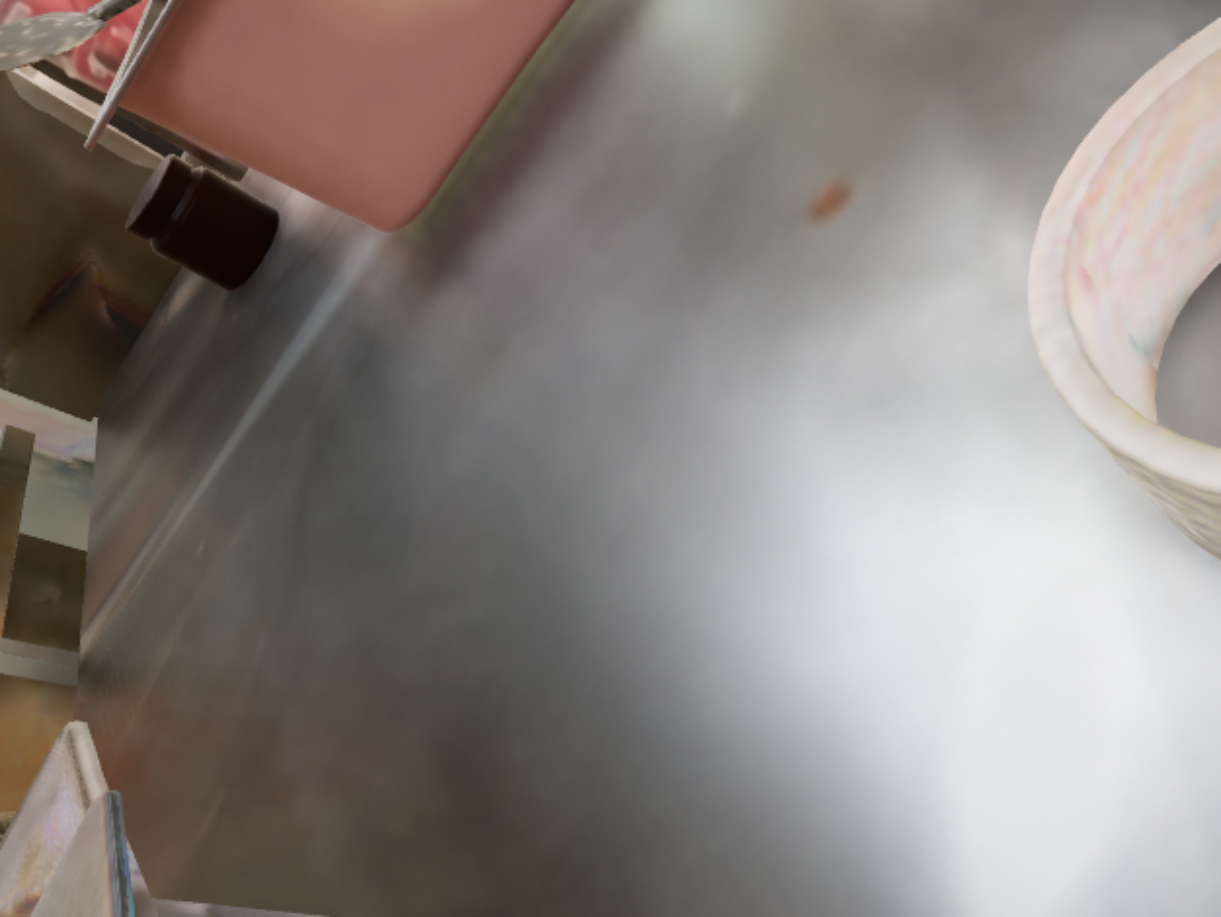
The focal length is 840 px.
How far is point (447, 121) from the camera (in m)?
0.459
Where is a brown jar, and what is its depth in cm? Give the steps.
Location: (180, 221)
Edge pixels: (179, 264), (228, 180)
Span in the image = √((228 - 179)² + (264 - 180)²) = 97 px
Real span ≈ 8.1 cm
Depth = focal length × real span / span in the image = 840 × 8.1 / 97 = 70.1 cm
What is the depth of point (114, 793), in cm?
15.2
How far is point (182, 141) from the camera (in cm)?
87.7
